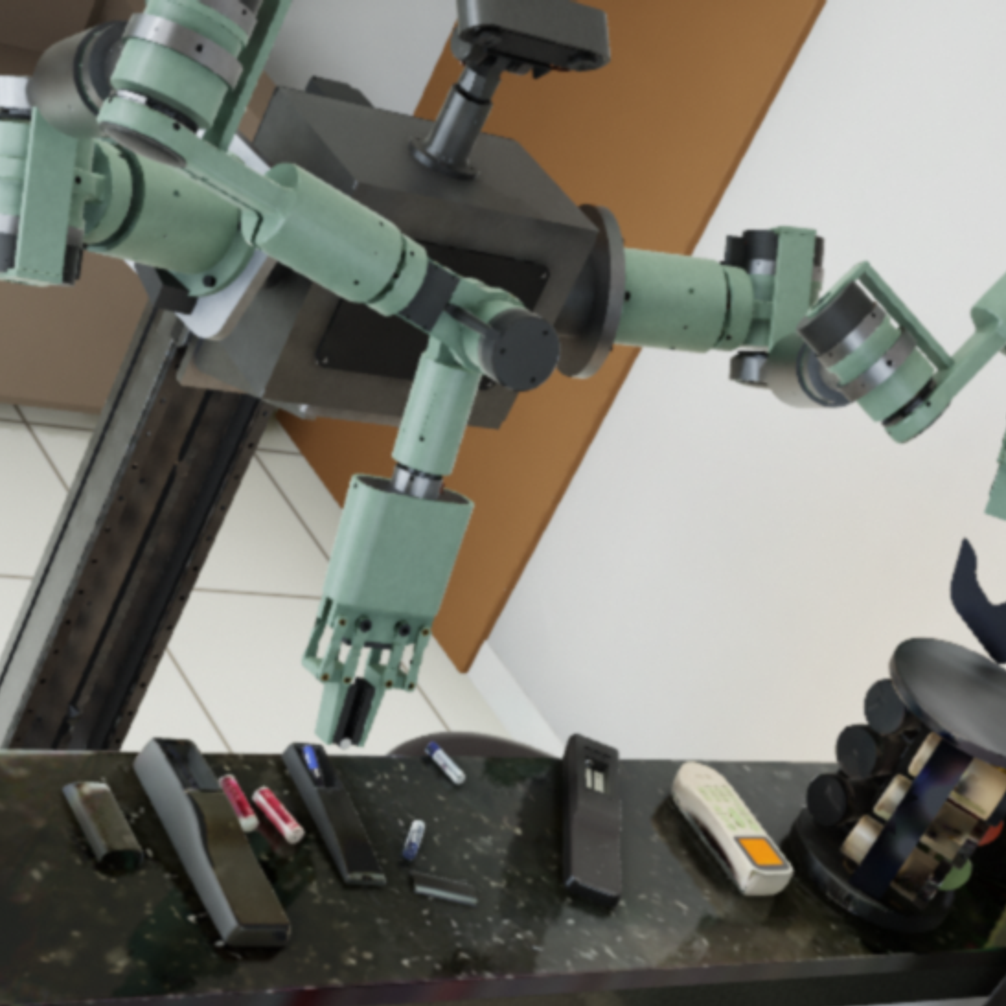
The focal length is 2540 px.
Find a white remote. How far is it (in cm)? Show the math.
Location: (756, 870)
Opposite edges: (681, 767), (776, 893)
Size in pixels = sqrt((776 - 681)**2 + (893 - 767)**2) = 158 px
Physical size ~ 14.4 cm
Depth = focal length * physical size / size in pixels = 2540 * 14.4 / 158 = 231.5 cm
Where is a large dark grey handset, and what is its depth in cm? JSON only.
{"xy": [197, 839], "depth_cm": 182.7}
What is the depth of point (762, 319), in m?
2.512
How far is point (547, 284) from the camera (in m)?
2.344
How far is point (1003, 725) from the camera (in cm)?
217.0
